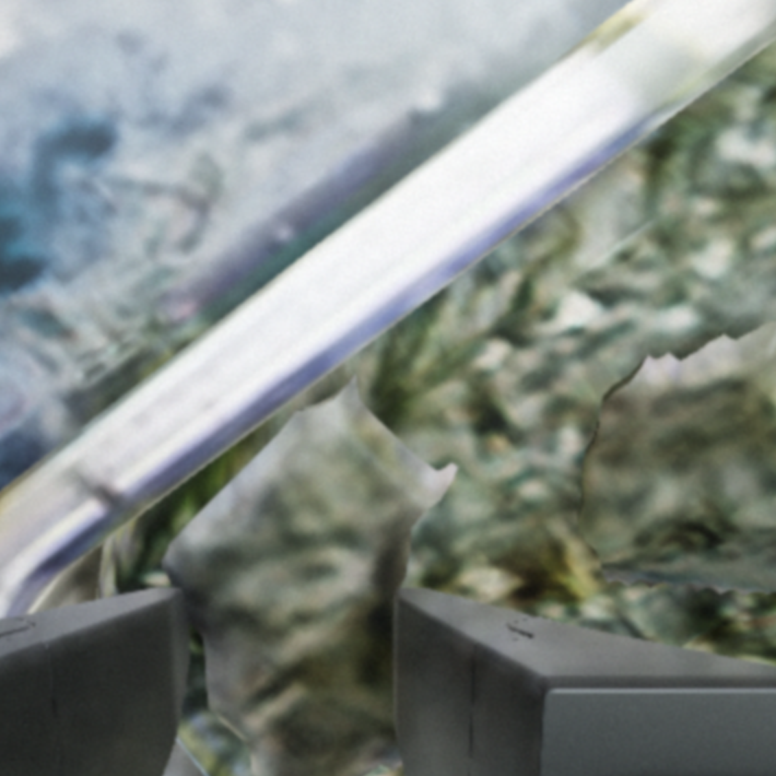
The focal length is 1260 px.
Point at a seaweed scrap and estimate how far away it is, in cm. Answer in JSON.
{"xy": [261, 562], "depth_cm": 15.3}
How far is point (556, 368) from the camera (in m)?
0.183
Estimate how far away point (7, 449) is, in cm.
21.4
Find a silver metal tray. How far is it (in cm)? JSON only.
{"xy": [683, 42], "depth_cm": 15.6}
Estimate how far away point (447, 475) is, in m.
0.151
